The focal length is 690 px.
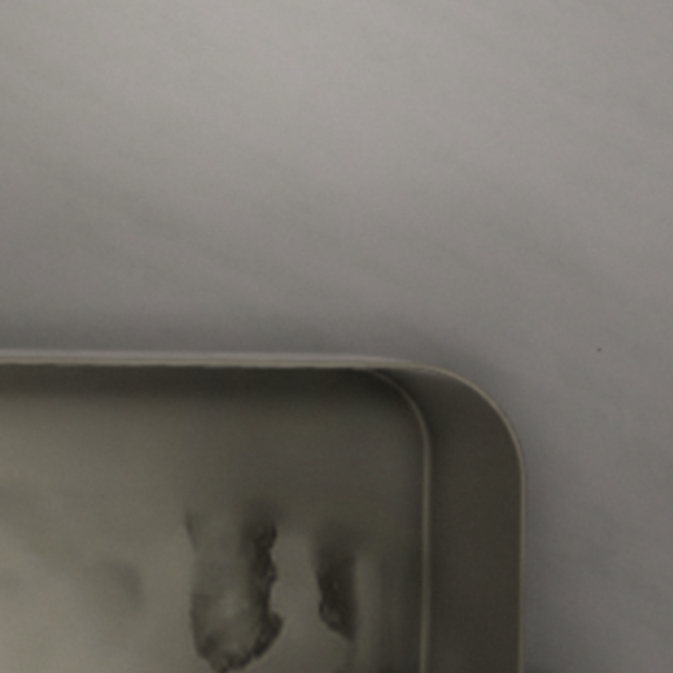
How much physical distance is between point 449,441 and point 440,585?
0.03 meters

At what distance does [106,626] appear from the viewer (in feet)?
0.52

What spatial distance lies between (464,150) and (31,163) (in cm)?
9.1

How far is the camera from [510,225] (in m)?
0.14

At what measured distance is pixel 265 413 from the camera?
15.0 centimetres

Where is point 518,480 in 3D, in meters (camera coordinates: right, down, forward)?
(0.031, 0.022, 0.119)

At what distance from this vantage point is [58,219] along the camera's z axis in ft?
0.48

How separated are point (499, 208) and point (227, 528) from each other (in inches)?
3.40

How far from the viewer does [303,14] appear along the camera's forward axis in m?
0.14

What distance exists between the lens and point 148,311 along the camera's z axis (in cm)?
15.0

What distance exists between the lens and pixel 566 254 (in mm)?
144

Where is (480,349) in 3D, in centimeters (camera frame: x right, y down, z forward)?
(3.1, 0.2, 14.8)

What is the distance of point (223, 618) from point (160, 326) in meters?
0.06

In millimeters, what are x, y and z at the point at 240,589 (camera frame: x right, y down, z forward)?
(-18, 49, 155)

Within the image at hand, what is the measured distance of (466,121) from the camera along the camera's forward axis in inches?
5.53

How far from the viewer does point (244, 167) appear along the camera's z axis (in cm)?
14.4
